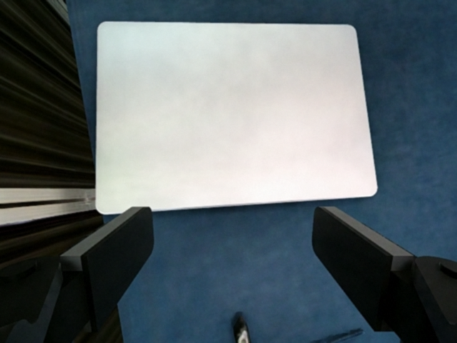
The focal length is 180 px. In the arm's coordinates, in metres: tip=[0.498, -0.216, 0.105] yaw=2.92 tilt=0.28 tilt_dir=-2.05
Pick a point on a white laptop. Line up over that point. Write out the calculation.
White laptop: pixel (185, 85)
Spot straight below the gripper: (222, 206)
Error right in the picture ≈ -0.041 m
Error up in the picture ≈ 0.128 m
Picture right, in the arm's axes = (cos(yaw), sin(yaw)) = (cos(2.92), sin(2.92)) = (-0.976, 0.220)
Picture up, in the arm's axes = (-sin(yaw), cos(yaw)) = (-0.220, -0.976)
Move = error right · picture right + error up · picture up = -0.041 · (-0.976, 0.220) + 0.128 · (-0.220, -0.976) = (0.012, -0.134) m
New position = tip + move = (0.498, -0.216) + (0.012, -0.134) = (0.510, -0.350) m
Distance to move = √(0.012² + (-0.134)²) = 0.135 m
Lined up before the move (within 0.02 m)? 0.135 ≥ 0.02, so no
